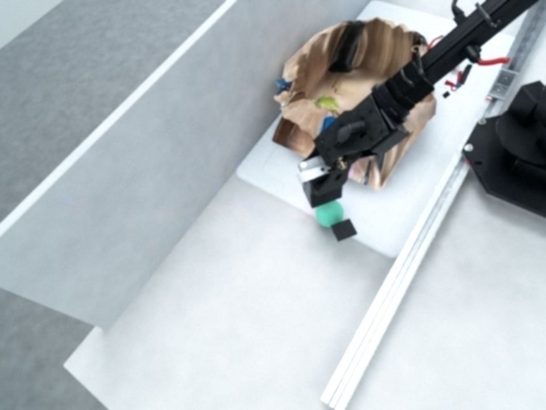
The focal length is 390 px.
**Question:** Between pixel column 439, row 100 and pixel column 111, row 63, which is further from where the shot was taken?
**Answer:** Probably pixel column 111, row 63.

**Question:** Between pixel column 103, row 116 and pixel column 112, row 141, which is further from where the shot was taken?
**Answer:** Probably pixel column 103, row 116.

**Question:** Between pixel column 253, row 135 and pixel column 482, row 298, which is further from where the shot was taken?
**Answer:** Probably pixel column 253, row 135.

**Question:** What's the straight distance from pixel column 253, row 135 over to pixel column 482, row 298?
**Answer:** It comes to 437 mm.

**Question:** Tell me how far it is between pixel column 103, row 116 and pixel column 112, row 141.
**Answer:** Straight line: 1601 mm.

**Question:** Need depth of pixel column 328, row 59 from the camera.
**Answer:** It's 725 mm away.

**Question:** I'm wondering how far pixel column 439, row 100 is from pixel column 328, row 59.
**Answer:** Close to 215 mm.

